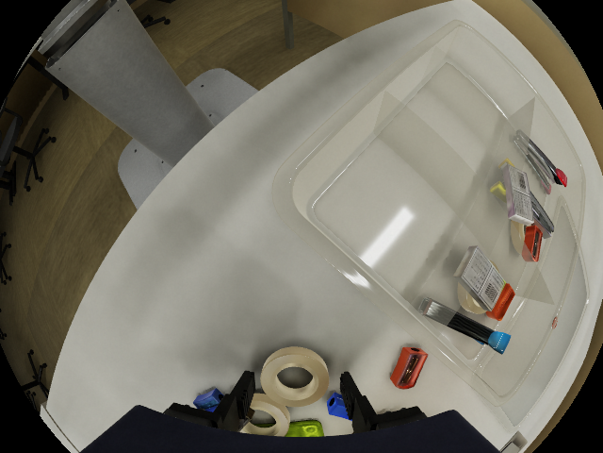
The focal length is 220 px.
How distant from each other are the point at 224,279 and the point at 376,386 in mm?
150

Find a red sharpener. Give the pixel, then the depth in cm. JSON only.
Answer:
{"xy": [401, 376], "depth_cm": 13.1}

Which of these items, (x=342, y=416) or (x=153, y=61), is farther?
(x=153, y=61)

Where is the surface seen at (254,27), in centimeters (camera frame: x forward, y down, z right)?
(104.5, -132.2, -31.1)

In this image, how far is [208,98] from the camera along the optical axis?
622 millimetres

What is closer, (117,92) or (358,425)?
(358,425)

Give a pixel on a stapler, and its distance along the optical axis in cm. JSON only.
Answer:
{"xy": [460, 324], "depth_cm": 12.4}

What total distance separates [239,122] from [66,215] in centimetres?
172.6

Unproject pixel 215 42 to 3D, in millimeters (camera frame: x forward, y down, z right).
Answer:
(1032, -1200, -564)

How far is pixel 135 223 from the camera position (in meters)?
0.157

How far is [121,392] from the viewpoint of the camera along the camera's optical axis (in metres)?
0.137

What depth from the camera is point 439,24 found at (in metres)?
0.190

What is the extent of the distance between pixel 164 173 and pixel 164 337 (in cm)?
59.2

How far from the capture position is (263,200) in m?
0.159

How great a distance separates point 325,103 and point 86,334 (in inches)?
13.63

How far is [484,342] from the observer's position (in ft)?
0.380

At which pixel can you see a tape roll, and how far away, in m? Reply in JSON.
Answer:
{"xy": [277, 394], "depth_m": 0.130}

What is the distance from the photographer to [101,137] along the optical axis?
0.966 m

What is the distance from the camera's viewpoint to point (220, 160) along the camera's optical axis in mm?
163
